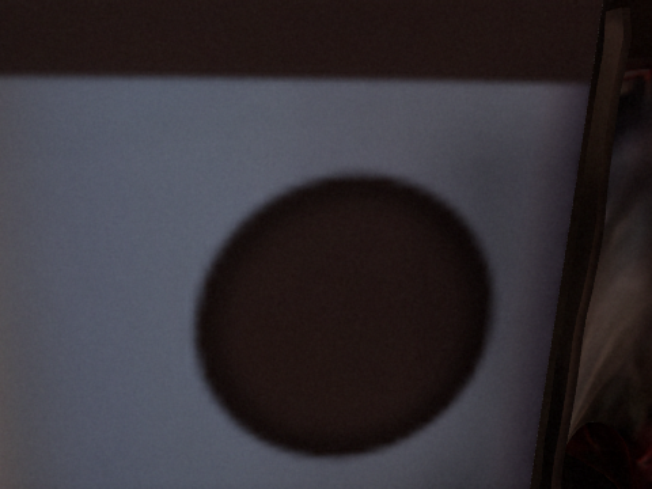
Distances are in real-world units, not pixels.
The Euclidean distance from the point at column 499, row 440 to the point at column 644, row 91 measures 18.1 cm.
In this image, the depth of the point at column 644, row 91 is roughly 18.7 cm.
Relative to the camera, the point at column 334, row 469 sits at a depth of 6.2 cm.
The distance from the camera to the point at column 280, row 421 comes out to 6.0 cm.
